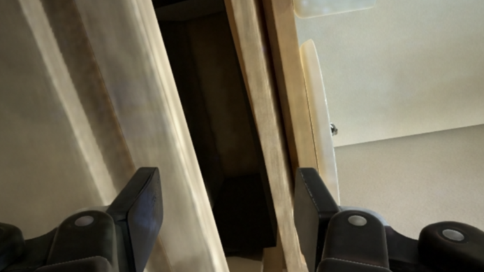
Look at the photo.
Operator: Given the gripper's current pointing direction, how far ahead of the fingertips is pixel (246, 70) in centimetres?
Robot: 22 cm.
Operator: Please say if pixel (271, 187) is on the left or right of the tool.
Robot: Right.
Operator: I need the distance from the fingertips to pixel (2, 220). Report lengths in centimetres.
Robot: 13 cm.
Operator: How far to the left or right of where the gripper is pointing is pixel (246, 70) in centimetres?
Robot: Right by 1 cm.
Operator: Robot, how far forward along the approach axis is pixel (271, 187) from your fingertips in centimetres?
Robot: 22 cm.
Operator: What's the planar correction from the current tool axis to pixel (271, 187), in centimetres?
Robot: Right by 4 cm and down by 10 cm.
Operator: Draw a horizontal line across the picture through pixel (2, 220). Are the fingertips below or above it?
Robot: Above.
